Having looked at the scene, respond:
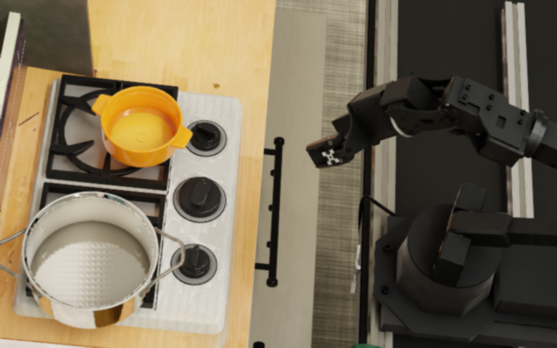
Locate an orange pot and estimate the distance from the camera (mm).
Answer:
(133,133), 1648 mm

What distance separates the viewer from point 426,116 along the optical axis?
4.436 ft

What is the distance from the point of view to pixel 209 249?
5.258 ft

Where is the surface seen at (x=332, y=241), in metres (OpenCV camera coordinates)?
(0.093, 0.115, 2.485)

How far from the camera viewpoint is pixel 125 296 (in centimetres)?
153.5

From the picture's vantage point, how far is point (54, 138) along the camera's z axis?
1645mm

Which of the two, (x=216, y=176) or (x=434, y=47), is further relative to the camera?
(x=434, y=47)

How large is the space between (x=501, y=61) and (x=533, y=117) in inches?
19.66

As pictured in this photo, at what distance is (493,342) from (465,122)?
1.121 ft

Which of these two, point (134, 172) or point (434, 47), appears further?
point (434, 47)

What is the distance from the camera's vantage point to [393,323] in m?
1.57

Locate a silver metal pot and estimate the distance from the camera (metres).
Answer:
[91,234], 1.570 metres

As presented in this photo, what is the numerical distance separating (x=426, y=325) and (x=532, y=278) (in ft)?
0.42

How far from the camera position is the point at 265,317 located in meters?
1.68

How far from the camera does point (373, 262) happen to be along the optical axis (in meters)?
1.63

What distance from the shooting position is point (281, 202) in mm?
1764

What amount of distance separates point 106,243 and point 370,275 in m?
0.30

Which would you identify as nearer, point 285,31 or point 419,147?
point 419,147

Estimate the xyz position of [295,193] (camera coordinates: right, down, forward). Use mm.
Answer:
(21, 24, 1773)
